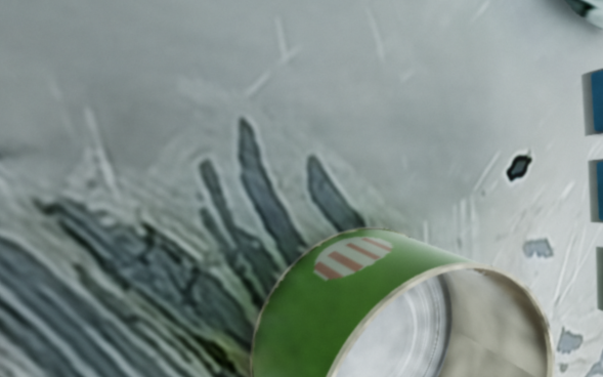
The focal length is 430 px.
more distant of the spot at pixel [10, 66] / the spot at pixel [513, 213] = the spot at pixel [513, 213]
the spot at pixel [412, 270] range from camera = 13.6 cm
camera depth of the spot at pixel [430, 137] = 19.5 cm
